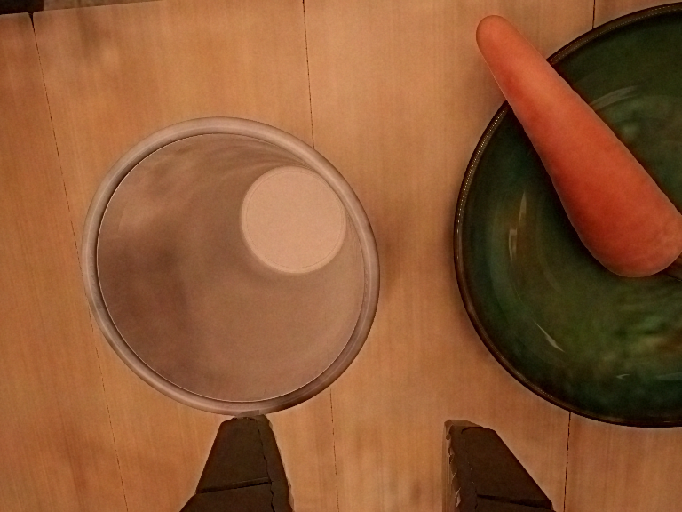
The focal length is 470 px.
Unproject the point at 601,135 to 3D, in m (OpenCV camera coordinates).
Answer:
(0.108, -0.050, 0.194)

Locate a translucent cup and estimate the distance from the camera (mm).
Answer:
[195,268], 222 mm

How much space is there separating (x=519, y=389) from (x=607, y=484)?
8.6 centimetres

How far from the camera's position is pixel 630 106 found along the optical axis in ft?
0.764

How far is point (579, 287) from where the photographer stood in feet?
0.848

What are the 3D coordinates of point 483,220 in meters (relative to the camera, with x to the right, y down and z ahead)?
(0.074, -0.019, 0.242)

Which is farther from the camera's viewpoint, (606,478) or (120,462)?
(120,462)

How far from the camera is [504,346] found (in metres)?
0.244

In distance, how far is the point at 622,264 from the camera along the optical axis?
220mm

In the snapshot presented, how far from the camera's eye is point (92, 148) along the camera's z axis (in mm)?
276

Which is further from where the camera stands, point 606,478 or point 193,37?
point 606,478

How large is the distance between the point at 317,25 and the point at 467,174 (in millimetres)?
114

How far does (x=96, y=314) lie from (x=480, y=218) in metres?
0.180

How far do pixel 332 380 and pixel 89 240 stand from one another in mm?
96

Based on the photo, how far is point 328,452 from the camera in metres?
0.309

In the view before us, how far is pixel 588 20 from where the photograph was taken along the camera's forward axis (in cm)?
23.5

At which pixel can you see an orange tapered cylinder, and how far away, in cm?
(638, 230), 20.6 cm

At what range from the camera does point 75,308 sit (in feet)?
0.992

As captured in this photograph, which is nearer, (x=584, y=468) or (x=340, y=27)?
(x=340, y=27)
